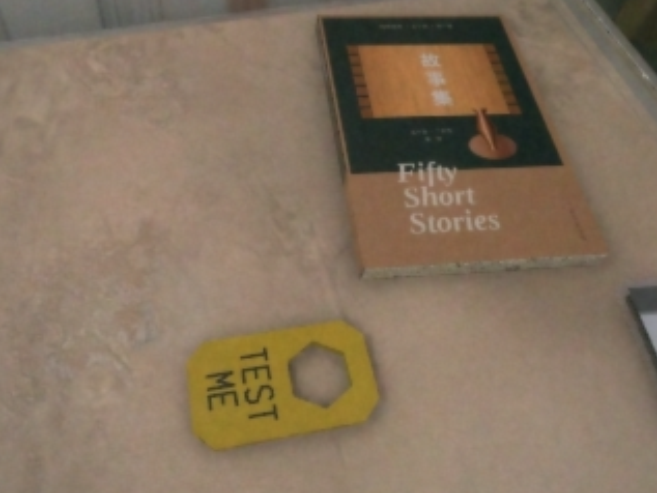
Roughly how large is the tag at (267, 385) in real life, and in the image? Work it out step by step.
True size ≈ 8.7 cm
Edges: (190, 400), (370, 366)
Apparent size = √((370 - 190)² + (400 - 366)²) = 183 px
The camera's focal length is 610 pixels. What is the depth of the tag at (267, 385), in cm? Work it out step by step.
Distance from the camera = focal length · true size / apparent size = 610 · 8.7 / 183 = 29.0 cm
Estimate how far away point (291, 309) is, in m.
0.319
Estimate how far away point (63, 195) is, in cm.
34.6
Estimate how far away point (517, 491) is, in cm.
27.8
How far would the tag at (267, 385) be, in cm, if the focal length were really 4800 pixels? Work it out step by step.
Distance from the camera = focal length · true size / apparent size = 4800 · 8.7 / 183 = 228.2 cm
